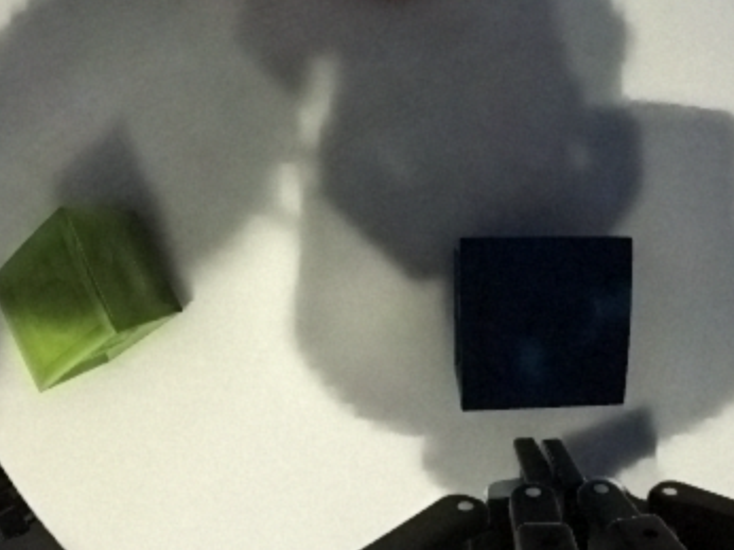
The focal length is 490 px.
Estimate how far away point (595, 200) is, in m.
0.192
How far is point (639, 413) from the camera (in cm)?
21.1
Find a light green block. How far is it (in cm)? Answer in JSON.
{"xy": [62, 291], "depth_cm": 14.5}
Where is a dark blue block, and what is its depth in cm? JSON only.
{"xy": [556, 287], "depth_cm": 14.7}
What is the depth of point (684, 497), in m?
0.112
